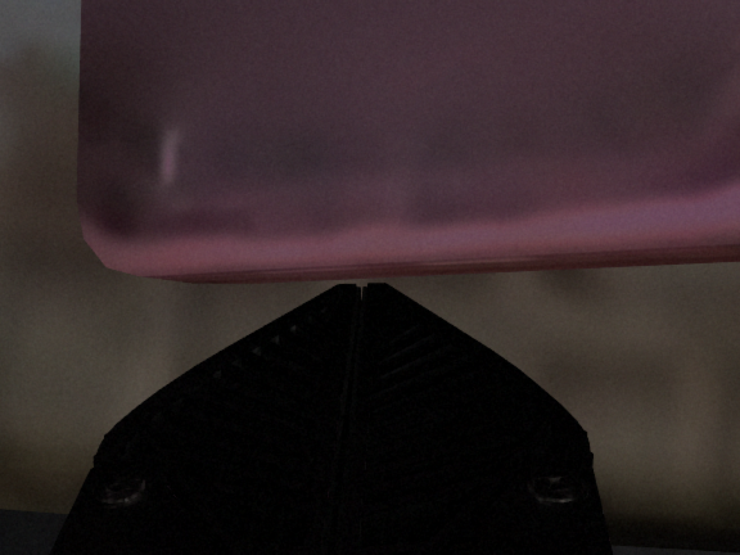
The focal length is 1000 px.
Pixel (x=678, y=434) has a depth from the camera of 15.5 centimeters.
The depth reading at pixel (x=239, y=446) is 10.4 centimeters.
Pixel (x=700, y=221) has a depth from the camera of 10.8 centimeters.
